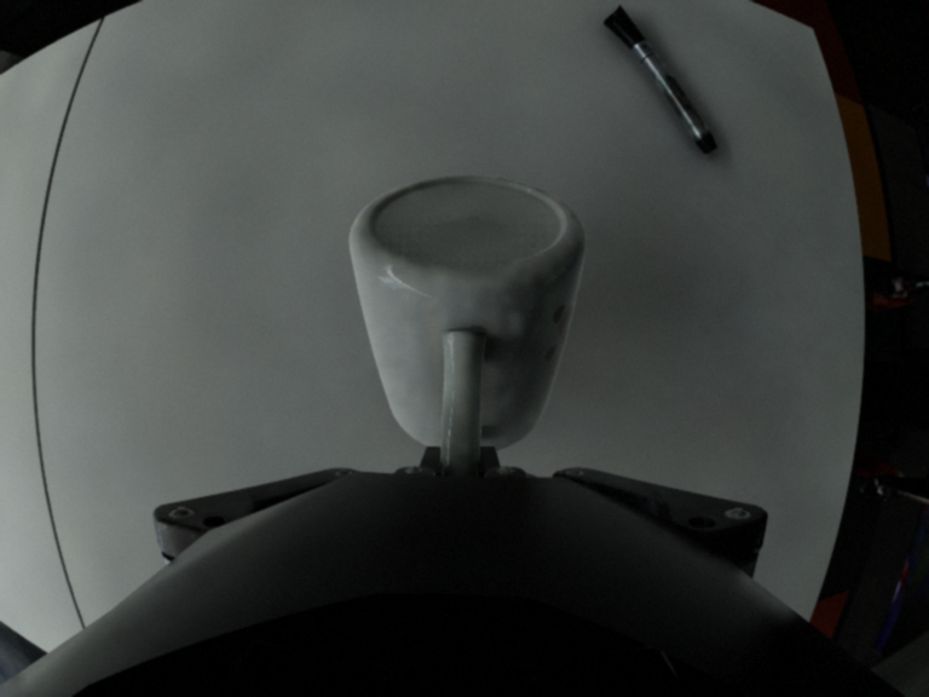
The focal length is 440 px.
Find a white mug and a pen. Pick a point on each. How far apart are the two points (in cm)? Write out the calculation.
White mug: pixel (489, 338), depth: about 15.1 cm
Pen: pixel (686, 110), depth: about 25.6 cm
Offset in the image plane: about 22.5 cm
Depth offset = 25.6 - 15.1 = 10.5 cm
Total distance = sqrt(offset in the image plane^2 + depth offset^2) = sqrt(22.5^2 + 10.5^2) = 24.8 cm
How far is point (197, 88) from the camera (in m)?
0.27
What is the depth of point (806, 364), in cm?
27.7
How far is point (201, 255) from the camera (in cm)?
27.1
